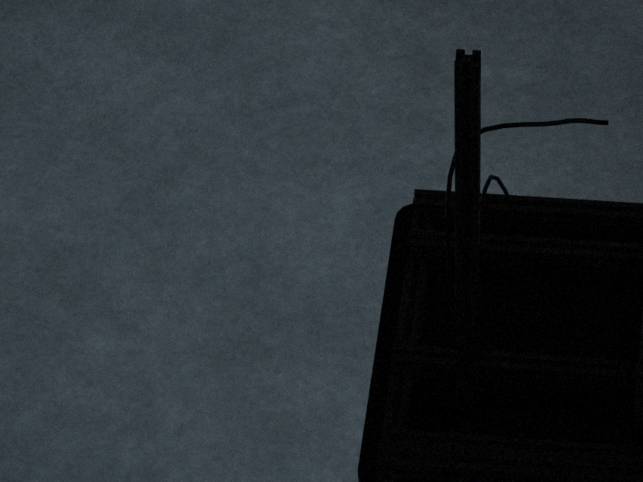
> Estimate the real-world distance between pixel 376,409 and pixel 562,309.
~0.2 metres
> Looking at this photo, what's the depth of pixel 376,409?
~2.7 metres
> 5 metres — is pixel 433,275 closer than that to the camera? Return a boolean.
true
